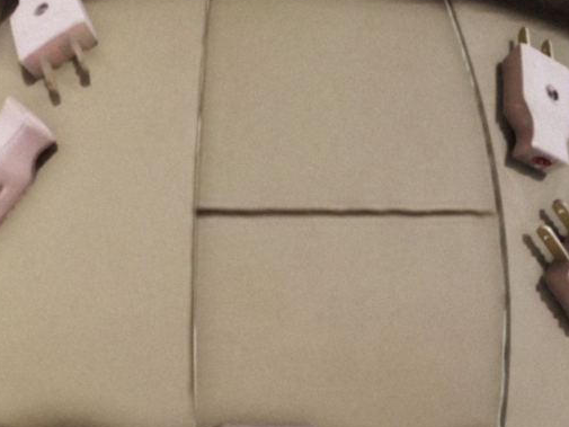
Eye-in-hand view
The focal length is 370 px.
The pink plug at (538, 119) is at a depth of 4in.
The photo places the spot at pixel (166, 56) at a depth of 4in.
The spot at pixel (275, 171) lies at roughly 4in from the camera.
distance from the pink plug at (538, 119) to the spot at pixel (260, 160) is roughly 4in
Relative to the camera, the spot at pixel (353, 186) sits at a depth of 4in.
The distance between the lens and the spot at pixel (35, 192) is 4in.
The distance from the camera to the spot at pixel (190, 147) is 4in.
